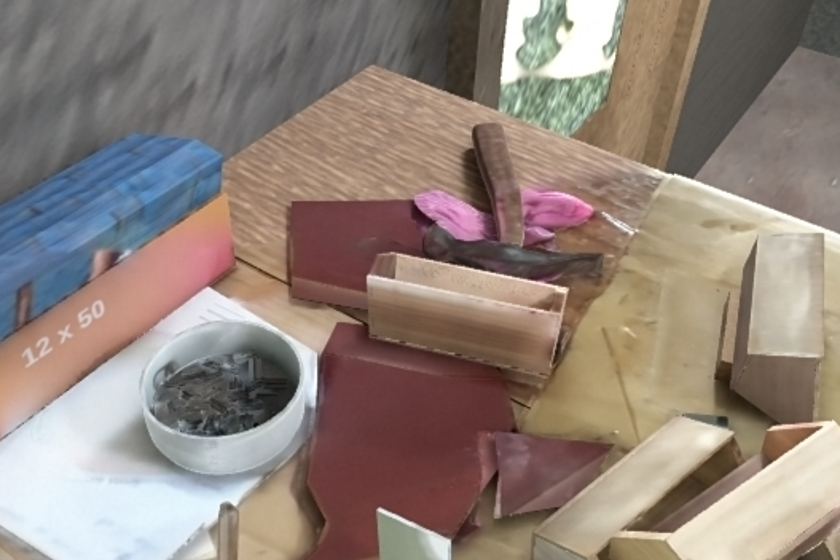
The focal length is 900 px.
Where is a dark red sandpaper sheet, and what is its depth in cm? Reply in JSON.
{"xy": [439, 445], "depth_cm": 54.0}
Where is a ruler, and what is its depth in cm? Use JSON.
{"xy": [410, 551], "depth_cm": 27.9}
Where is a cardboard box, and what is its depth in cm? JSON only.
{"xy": [83, 294], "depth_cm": 54.9}
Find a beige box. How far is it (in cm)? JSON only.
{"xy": [786, 496], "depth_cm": 42.0}
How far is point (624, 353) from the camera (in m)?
0.606
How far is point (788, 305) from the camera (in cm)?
55.7
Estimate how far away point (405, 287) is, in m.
0.561
